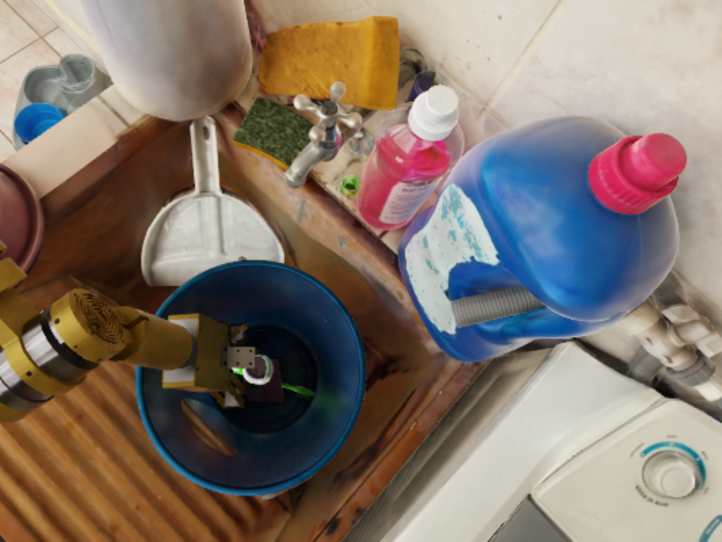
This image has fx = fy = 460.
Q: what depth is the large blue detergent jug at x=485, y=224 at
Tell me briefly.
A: Roughly 38.1 centimeters from the viewpoint.
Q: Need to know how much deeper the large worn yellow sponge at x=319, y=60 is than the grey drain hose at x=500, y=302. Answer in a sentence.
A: The large worn yellow sponge at x=319, y=60 sits 7.3 centimeters further back.
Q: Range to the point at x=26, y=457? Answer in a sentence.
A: That's 51.5 centimeters.
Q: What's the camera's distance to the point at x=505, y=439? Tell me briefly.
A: Looks like 56.3 centimeters.
